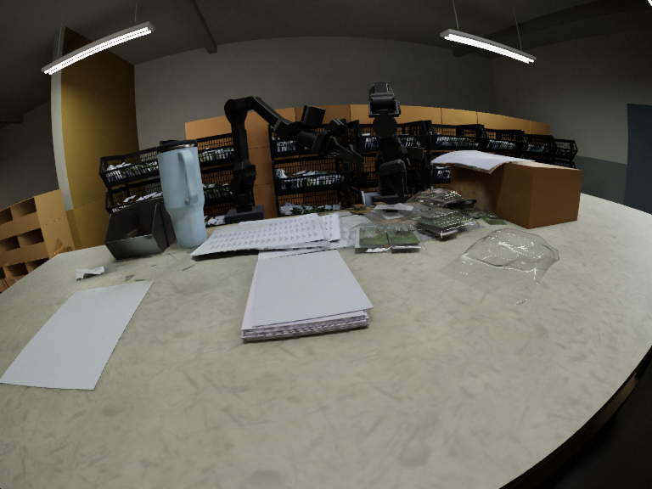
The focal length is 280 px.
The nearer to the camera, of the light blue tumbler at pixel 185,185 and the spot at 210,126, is the light blue tumbler at pixel 185,185.
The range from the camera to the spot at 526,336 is 0.25 meters.
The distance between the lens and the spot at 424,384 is 0.22 meters.
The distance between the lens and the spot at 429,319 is 0.31 meters.
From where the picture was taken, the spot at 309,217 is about 0.73 meters away.
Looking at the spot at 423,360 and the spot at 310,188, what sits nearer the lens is the spot at 423,360.
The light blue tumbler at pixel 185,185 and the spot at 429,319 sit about 0.57 meters from each other.
